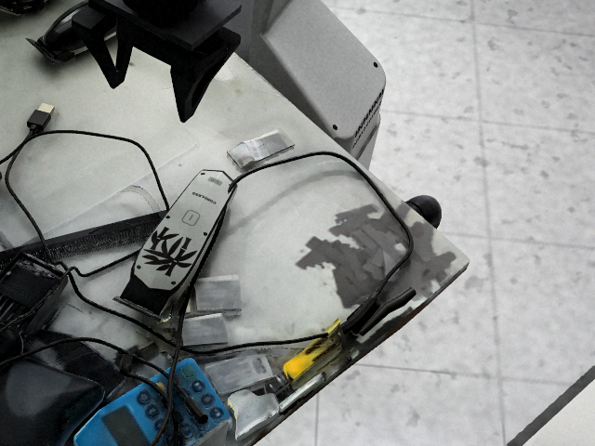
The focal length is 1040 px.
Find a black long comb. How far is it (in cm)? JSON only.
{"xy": [143, 221], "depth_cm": 86.6}
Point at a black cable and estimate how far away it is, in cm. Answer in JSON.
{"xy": [187, 350], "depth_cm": 79.4}
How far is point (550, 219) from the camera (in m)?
2.217
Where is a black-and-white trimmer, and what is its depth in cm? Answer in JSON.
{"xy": [176, 239], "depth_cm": 81.8}
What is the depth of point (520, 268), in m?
2.130
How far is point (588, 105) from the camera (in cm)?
243.6
